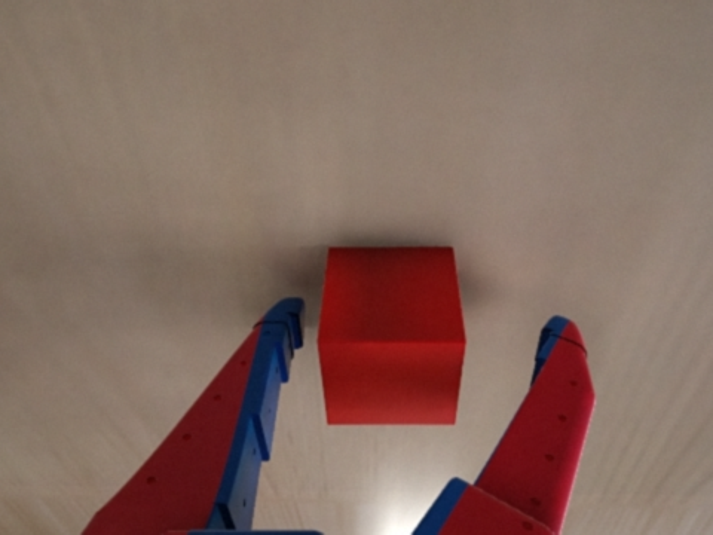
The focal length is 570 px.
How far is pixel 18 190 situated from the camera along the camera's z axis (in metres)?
0.133

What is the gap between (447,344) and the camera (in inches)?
4.54

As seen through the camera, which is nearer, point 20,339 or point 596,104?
point 596,104

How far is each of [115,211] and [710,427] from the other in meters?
0.192

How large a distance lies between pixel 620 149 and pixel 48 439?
20.1cm

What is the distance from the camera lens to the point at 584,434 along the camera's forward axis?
0.349ft

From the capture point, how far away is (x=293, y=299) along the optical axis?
14.1 centimetres

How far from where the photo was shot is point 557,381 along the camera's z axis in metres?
0.115

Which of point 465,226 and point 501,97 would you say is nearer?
point 501,97

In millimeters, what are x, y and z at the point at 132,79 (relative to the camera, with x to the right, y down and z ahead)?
(-44, -37, 114)

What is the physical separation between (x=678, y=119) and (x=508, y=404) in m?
0.101

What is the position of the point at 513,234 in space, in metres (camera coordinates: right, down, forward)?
(0.038, -0.008, 0.135)

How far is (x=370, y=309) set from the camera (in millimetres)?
122

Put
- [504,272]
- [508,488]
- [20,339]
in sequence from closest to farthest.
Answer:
[508,488], [504,272], [20,339]

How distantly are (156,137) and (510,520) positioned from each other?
0.099 meters

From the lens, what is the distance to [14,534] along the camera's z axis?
0.834 feet

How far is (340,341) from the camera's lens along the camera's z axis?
0.116 meters
